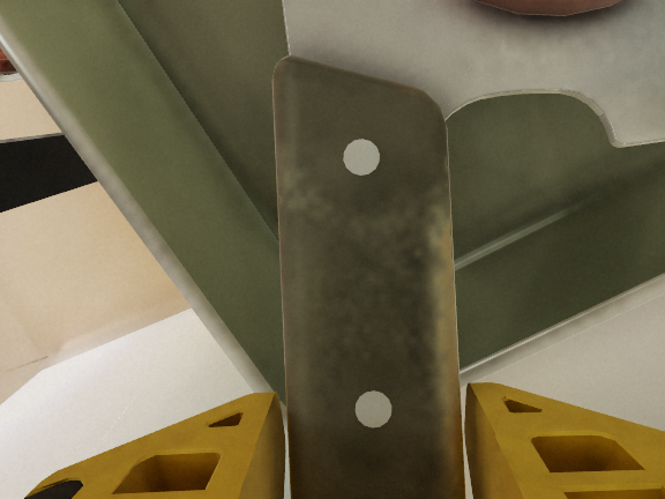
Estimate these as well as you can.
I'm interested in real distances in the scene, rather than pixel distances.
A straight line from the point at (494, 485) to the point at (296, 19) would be 3.2 inches long.
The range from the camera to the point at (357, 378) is 3.2 inches.
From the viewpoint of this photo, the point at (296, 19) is 3.8 inches away.
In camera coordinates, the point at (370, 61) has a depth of 3.8 inches.
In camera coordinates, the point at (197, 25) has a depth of 6.9 inches.
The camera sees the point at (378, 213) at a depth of 3.2 inches.
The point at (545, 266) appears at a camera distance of 6.4 inches.
